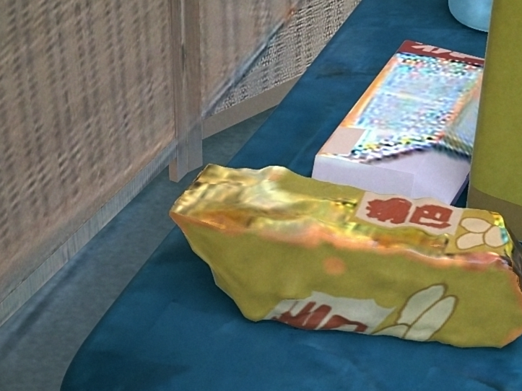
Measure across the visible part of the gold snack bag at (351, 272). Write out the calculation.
Actual size ~ 7.1 cm
Endpoints: (343, 330), (365, 189)
Size in pixels = sqrt((365 - 343)**2 + (330 - 189)**2) = 143 px
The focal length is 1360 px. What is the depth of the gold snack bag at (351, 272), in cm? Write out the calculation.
Depth = focal length * actual size / size in pixels = 1360 * 7.1 / 143 = 67.5 cm
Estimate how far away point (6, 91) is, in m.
1.550
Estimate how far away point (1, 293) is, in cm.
167.9
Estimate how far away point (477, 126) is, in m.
0.716
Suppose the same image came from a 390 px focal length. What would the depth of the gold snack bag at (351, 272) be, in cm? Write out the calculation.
Depth = focal length * actual size / size in pixels = 390 * 7.1 / 143 = 19.4 cm
